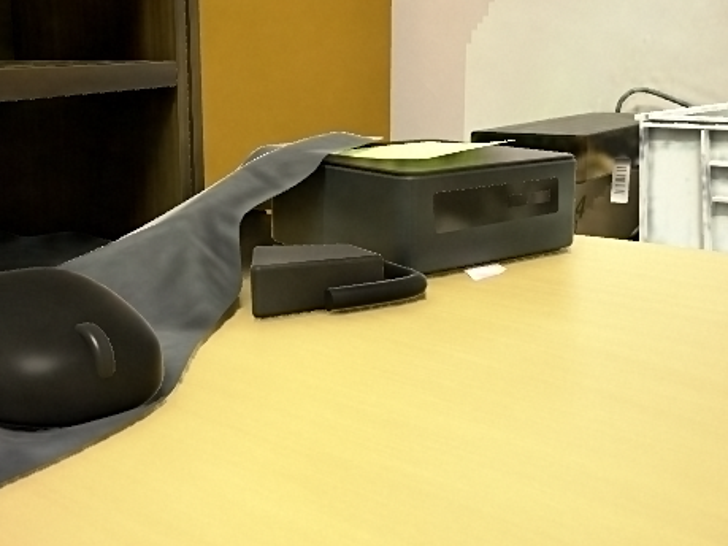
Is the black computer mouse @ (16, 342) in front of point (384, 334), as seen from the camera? Yep.
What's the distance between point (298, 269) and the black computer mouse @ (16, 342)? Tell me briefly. Roughly 13.5 centimetres.
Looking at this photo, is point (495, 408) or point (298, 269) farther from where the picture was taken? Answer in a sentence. It's point (298, 269).
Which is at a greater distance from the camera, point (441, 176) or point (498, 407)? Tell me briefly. Point (441, 176), by depth.
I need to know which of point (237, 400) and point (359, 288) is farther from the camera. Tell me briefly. Farther: point (359, 288)
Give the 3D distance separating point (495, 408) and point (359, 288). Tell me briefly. roughly 11.6 centimetres
